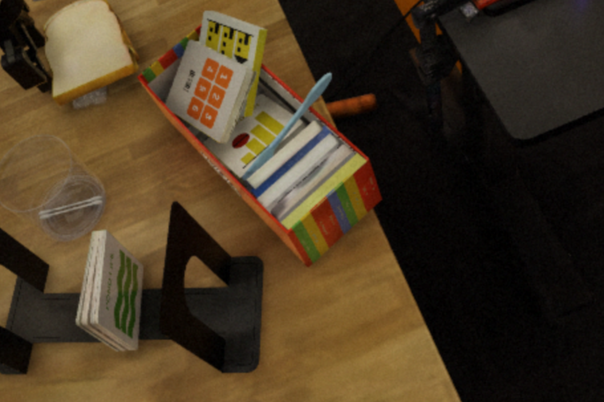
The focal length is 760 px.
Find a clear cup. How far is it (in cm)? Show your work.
Position in the image: (72, 191)
Edge pixels: (9, 150), (90, 230)
Apparent size = √((90 - 9)² + (230 - 150)²) = 114 px
Physical size ≈ 12.6 cm
Distance from the camera = focal length × physical size / apparent size = 760 × 12.6 / 114 = 84.0 cm
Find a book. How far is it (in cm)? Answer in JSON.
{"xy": [272, 163], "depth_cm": 74.1}
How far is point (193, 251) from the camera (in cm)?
70.8
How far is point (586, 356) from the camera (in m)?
1.326
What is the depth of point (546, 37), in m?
0.817
